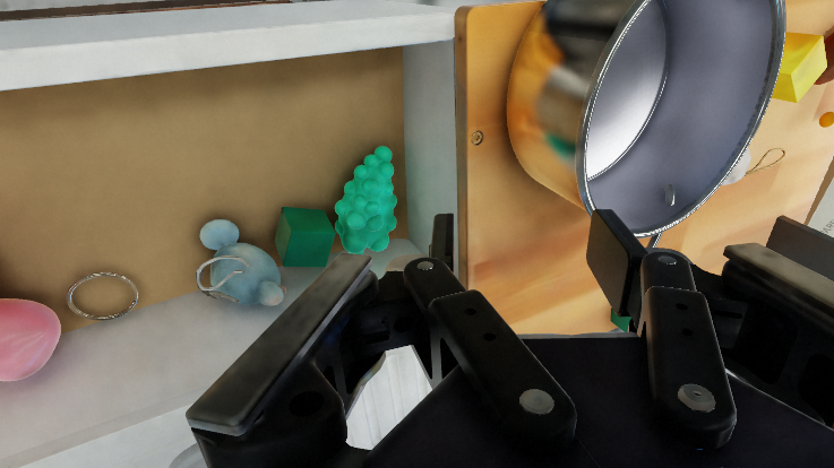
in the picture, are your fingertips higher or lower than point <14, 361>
higher
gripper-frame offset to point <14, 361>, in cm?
24.2 cm to the left; 8.2 cm down; 2.7 cm forward
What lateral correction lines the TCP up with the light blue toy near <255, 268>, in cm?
14.4 cm to the left
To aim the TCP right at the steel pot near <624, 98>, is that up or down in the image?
up
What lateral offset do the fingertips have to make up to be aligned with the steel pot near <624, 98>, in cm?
7.8 cm to the right
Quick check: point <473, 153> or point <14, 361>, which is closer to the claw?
point <473, 153>
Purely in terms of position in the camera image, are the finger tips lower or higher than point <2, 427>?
higher
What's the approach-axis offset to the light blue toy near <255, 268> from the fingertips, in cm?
9.6 cm
